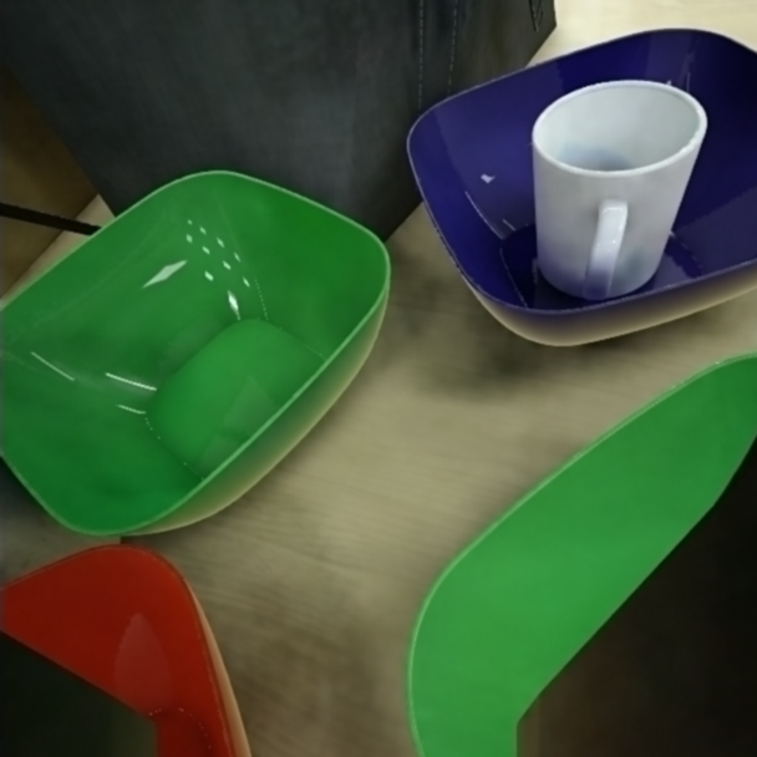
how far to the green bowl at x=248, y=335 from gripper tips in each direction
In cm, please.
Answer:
It's 9.3 cm left, 10.7 cm up and 26.7 cm forward.
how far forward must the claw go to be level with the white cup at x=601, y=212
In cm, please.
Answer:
15.2 cm more.
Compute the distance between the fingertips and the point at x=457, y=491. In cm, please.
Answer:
My estimate: 18.7 cm.
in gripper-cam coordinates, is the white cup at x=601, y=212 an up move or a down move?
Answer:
Looks like up.
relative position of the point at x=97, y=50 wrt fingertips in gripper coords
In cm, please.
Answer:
It's 17.1 cm left, 27.2 cm up and 22.0 cm forward.
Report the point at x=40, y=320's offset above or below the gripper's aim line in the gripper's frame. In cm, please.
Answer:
Move 10.9 cm up.
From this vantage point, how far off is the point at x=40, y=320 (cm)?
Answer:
Around 30.6 cm.
